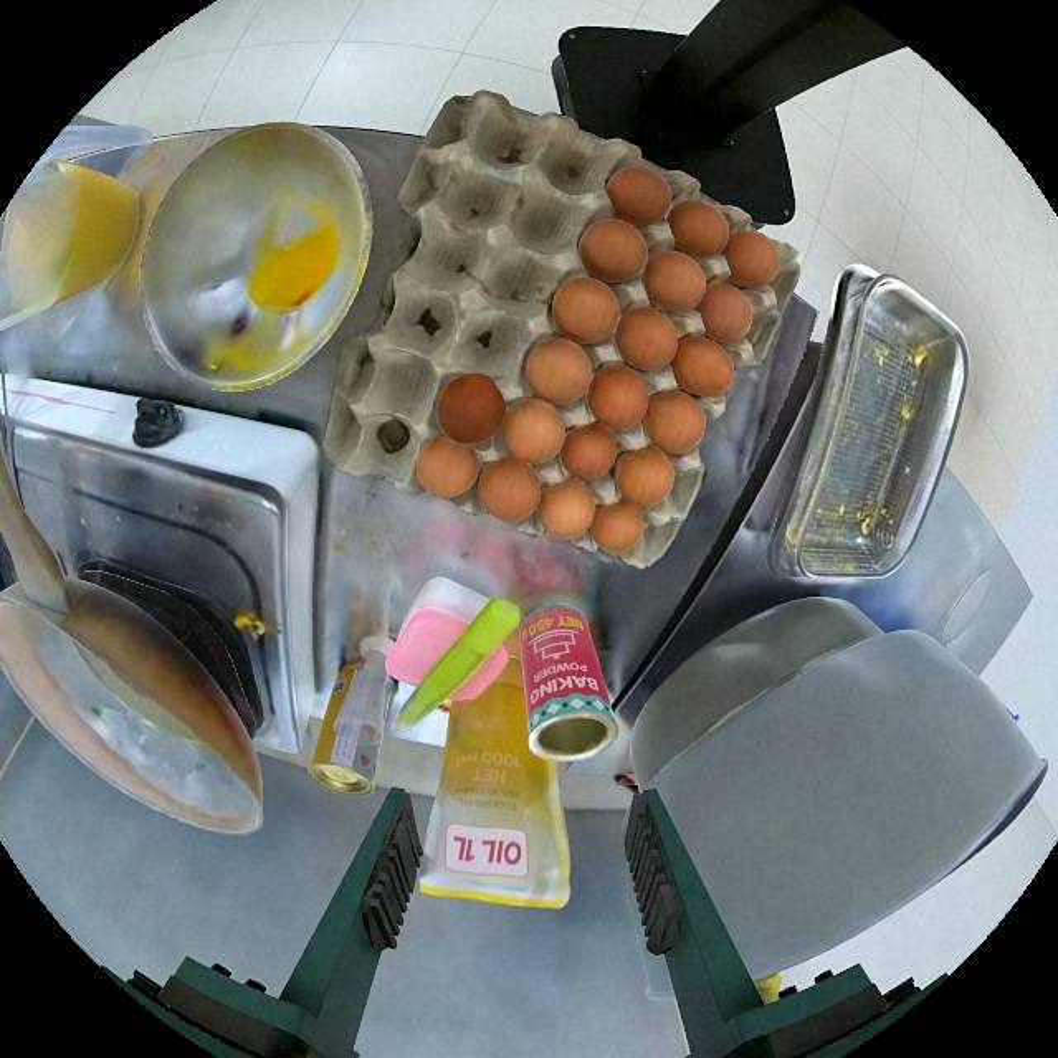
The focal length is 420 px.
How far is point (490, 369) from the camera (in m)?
0.293
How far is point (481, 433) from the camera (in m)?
0.275
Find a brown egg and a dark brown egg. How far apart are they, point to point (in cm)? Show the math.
Brown egg: pixel (652, 328), depth ≈ 25.0 cm
Dark brown egg: pixel (480, 402), depth ≈ 26.4 cm
Difference in the image plane ≈ 12.4 cm
Depth difference = 26.4 - 25.0 = 1.4 cm
Total distance = sqrt(difference in the image plane^2 + depth difference^2) = sqrt(12.4^2 + 1.4^2) = 12.5 cm
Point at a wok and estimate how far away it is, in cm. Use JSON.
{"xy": [138, 718], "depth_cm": 28.7}
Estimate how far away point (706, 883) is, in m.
0.221
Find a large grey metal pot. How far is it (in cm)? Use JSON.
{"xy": [824, 744], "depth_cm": 23.1}
